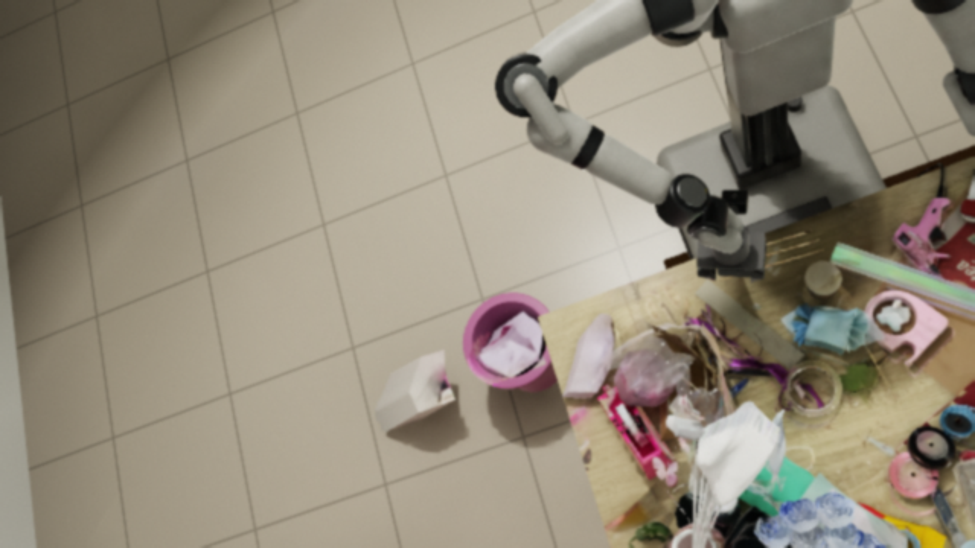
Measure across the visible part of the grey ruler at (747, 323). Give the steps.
Real size ≈ 21.3 cm
Edges: (701, 286), (796, 362)
Size in the image = √((796 − 701)² + (362 − 286)²) = 122 px
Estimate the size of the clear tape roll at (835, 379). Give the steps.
Real size ≈ 9.6 cm
Edges: (783, 389), (842, 389)
Size in the image = 842 − 783 = 59 px
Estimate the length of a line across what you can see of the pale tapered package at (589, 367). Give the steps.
Real size ≈ 15.9 cm
Edges: (581, 397), (605, 313)
Size in the image = √((605 − 581)² + (397 − 313)²) = 87 px
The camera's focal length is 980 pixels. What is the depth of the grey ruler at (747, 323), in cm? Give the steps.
Distance from the camera = focal length × real size ÷ size in the image = 980 × 21.3 ÷ 122 = 171.1 cm
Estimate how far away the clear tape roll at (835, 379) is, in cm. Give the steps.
Distance from the camera = focal length × real size ÷ size in the image = 980 × 9.6 ÷ 59 = 159.5 cm
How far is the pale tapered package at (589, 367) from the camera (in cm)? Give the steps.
Distance from the camera = focal length × real size ÷ size in the image = 980 × 15.9 ÷ 87 = 179.1 cm
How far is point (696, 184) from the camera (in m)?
1.407
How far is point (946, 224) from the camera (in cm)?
167.9
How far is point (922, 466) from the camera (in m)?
1.559
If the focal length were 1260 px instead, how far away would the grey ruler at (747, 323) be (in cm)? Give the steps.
Distance from the camera = focal length × real size ÷ size in the image = 1260 × 21.3 ÷ 122 = 220.0 cm
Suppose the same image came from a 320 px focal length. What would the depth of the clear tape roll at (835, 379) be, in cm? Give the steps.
Distance from the camera = focal length × real size ÷ size in the image = 320 × 9.6 ÷ 59 = 52.1 cm
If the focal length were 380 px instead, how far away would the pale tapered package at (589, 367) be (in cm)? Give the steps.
Distance from the camera = focal length × real size ÷ size in the image = 380 × 15.9 ÷ 87 = 69.4 cm
